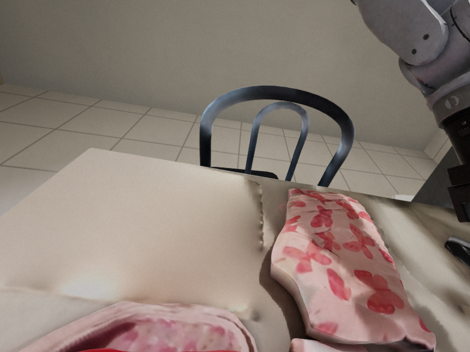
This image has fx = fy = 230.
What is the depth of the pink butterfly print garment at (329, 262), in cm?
32.1
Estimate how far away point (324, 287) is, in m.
0.269
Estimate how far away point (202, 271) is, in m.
0.306
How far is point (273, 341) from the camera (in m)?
0.258
